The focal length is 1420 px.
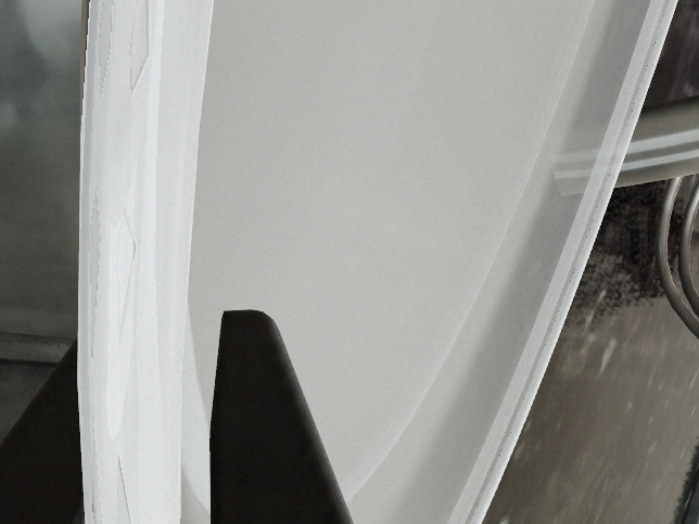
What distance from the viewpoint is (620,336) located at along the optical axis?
1.641ft

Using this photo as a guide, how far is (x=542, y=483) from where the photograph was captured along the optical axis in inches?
18.39

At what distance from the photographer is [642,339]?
528mm

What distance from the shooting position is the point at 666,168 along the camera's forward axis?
31.9cm

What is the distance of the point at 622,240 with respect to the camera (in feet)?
1.537

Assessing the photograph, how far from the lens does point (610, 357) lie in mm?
497

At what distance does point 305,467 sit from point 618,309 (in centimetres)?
42.4

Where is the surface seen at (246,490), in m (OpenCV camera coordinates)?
(-0.005, 0.012, 0.072)

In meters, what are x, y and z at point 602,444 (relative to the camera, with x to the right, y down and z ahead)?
(0.093, 0.067, 0.522)

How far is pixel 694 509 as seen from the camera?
2.315ft

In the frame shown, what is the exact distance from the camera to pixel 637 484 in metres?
0.590

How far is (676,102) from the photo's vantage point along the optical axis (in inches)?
12.58

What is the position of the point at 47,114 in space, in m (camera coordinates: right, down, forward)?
(-0.076, -0.037, 0.354)
